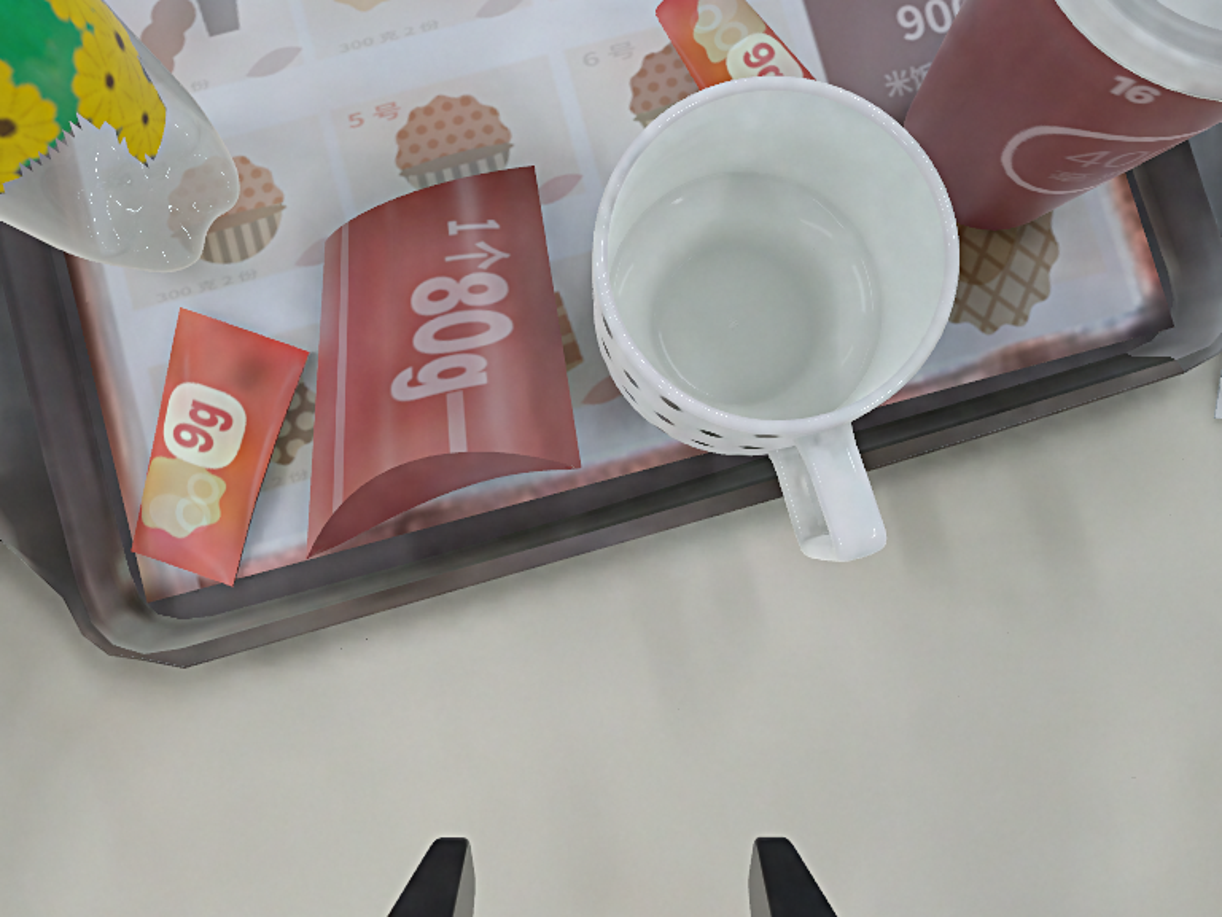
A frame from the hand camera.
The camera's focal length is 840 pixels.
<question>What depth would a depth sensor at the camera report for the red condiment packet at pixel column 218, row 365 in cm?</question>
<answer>28.1</answer>
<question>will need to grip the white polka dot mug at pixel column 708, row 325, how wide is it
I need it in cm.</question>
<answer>8.6</answer>
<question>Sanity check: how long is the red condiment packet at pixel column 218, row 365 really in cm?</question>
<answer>8.2</answer>
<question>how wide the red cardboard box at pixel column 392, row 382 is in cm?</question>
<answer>7.8</answer>
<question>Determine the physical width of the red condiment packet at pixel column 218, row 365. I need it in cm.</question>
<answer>4.1</answer>
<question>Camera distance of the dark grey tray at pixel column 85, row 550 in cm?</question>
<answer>27.3</answer>
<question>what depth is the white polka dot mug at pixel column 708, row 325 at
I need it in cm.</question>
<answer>28.3</answer>
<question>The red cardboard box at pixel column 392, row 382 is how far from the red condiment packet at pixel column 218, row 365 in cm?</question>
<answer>8.0</answer>
